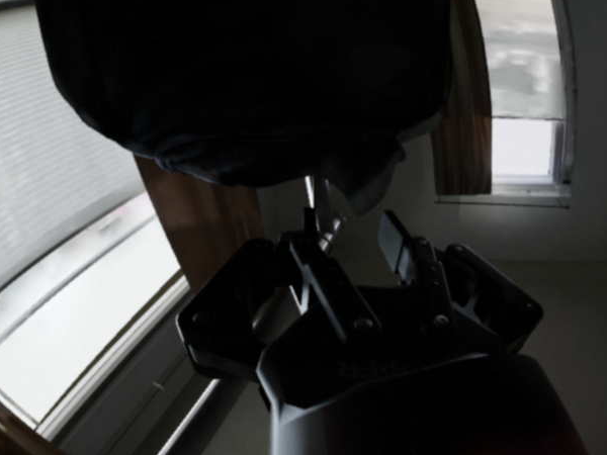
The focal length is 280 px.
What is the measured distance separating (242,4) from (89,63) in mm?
117

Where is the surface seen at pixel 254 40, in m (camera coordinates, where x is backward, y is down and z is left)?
(-0.168, -0.134, 0.034)

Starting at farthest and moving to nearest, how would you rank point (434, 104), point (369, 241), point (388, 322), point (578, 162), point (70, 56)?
1. point (369, 241)
2. point (578, 162)
3. point (434, 104)
4. point (70, 56)
5. point (388, 322)

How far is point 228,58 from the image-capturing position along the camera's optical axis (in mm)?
165

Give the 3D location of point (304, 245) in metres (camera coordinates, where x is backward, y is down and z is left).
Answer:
(-0.120, 0.008, 0.000)

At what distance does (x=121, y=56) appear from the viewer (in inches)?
5.39

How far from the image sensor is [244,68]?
17.1 cm

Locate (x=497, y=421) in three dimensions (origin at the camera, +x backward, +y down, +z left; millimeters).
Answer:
(-29, 30, -30)

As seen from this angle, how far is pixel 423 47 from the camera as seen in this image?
25.1 cm

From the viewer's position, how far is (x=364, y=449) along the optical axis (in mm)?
33

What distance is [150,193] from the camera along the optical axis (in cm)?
90.3

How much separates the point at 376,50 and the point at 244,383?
1.000ft

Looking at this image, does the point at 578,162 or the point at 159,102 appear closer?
the point at 159,102

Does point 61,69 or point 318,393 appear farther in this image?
point 61,69

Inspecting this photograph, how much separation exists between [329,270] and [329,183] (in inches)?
74.13

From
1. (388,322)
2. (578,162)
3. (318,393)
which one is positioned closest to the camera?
(318,393)

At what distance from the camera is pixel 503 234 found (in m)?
1.577

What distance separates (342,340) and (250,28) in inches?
7.95

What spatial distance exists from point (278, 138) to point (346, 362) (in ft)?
0.477

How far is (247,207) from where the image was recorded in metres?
1.462

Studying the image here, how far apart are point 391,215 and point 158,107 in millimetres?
171

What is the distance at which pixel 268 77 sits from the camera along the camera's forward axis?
7.05 inches

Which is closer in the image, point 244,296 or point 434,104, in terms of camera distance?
point 244,296
